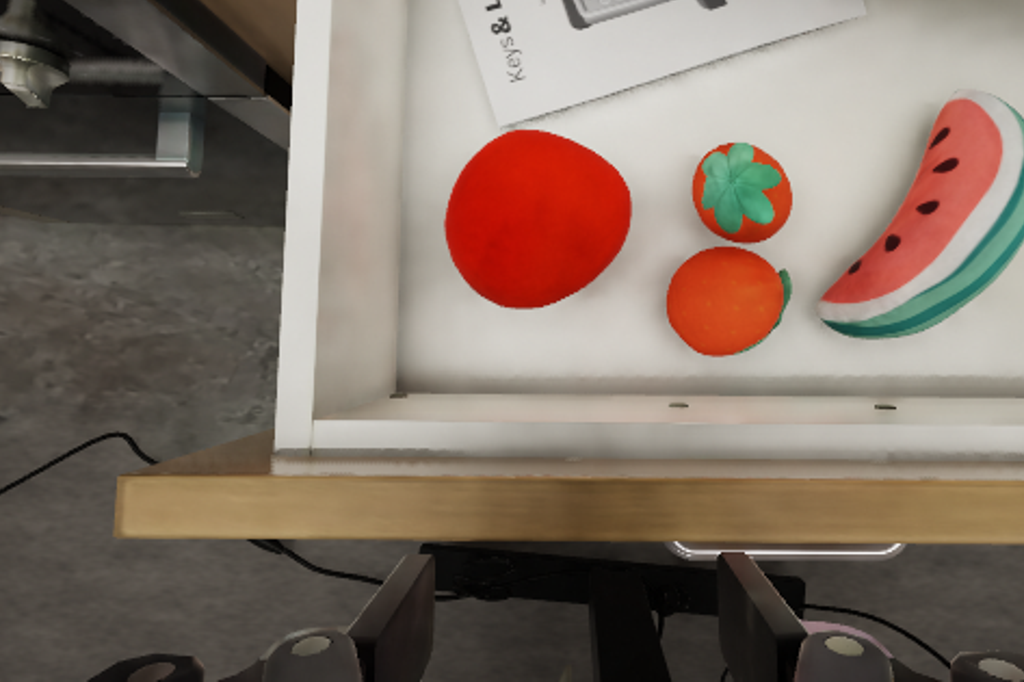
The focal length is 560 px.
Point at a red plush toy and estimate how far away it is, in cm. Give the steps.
Location: (544, 245)
Endpoints: (494, 303), (575, 140)
Span in the image = √((575 − 494)² + (303 − 140)²) = 182 px
True span ≈ 7.5 cm
Distance from the camera = focal length × true span ÷ span in the image = 560 × 7.5 ÷ 182 = 23.1 cm
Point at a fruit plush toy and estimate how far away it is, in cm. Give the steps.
Location: (743, 304)
Endpoints: (699, 352), (750, 251)
Span in the image = √((750 − 699)² + (352 − 251)²) = 113 px
True span ≈ 5.3 cm
Distance from the camera = focal length × true span ÷ span in the image = 560 × 5.3 ÷ 113 = 26.3 cm
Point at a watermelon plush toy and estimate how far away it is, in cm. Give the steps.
Location: (916, 254)
Endpoints: (878, 339), (1021, 115)
Span in the image = √((1021 − 878)² + (339 − 115)²) = 266 px
True span ≈ 11.8 cm
Distance from the camera = focal length × true span ÷ span in the image = 560 × 11.8 ÷ 266 = 24.8 cm
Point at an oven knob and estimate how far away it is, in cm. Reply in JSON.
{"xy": [35, 68], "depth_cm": 33.7}
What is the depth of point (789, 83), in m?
0.307
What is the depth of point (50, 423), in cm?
99.9
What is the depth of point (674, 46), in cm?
29.9
